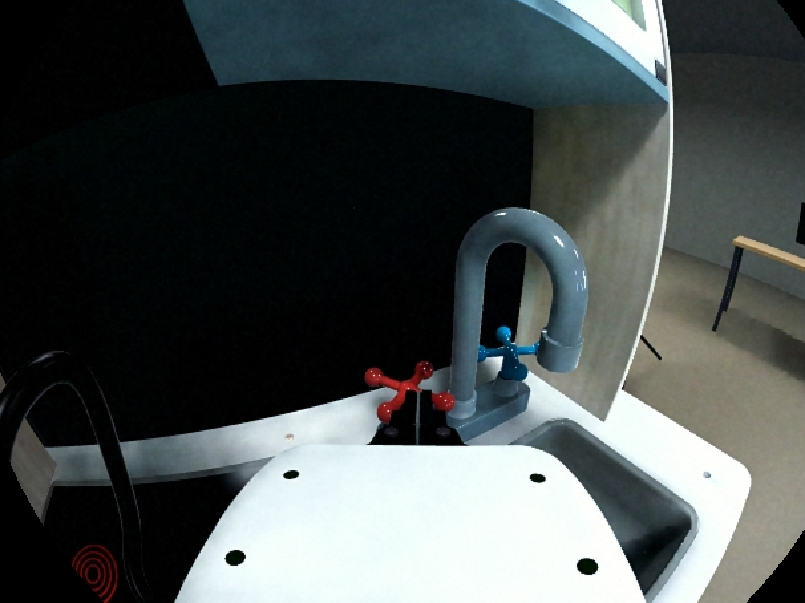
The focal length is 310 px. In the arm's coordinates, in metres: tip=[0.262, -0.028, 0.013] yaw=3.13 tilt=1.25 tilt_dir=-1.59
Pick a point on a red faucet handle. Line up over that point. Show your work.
Red faucet handle: at (376, 379)
Where the gripper would land: (419, 467)
Offset right in the picture: about -0.027 m
Offset up in the picture: about 0.024 m
Picture right, in the arm's axes = (cos(yaw), sin(yaw)) = (cos(3.13), sin(3.13)) = (-1.000, 0.012)
Picture up, in the arm's axes = (-sin(yaw), cos(yaw)) = (-0.012, -1.000)
Move = offset right * picture right + offset up * picture up = -0.027 * (-1.000, 0.012) + 0.024 * (-0.012, -1.000) = (0.027, -0.024) m
New position = tip + move = (0.262, -0.028) + (0.027, -0.024) = (0.289, -0.052) m
Distance to move = sqrt(0.027^2 + (-0.024)^2) = 0.036 m
Already lined up (within 0.02 m)? 0.036 >= 0.02, so no
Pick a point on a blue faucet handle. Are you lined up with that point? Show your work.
Blue faucet handle: at (517, 372)
Where the gripper would land: (419, 467)
Offset right in the picture: about 0.066 m
Offset up in the picture: about 0.031 m
Picture right, in the arm's axes = (cos(yaw), sin(yaw)) = (cos(3.13), sin(3.13)) = (-1.000, 0.012)
Picture up, in the arm's axes = (-sin(yaw), cos(yaw)) = (-0.012, -1.000)
Move = offset right * picture right + offset up * picture up = 0.066 * (-1.000, 0.012) + 0.031 * (-0.012, -1.000) = (-0.066, -0.030) m
New position = tip + move = (0.262, -0.028) + (-0.066, -0.030) = (0.196, -0.058) m
Distance to move = sqrt((-0.066)^2 + (-0.030)^2) = 0.072 m
Lined up (within 0.02 m)? 0.072 >= 0.02, so no
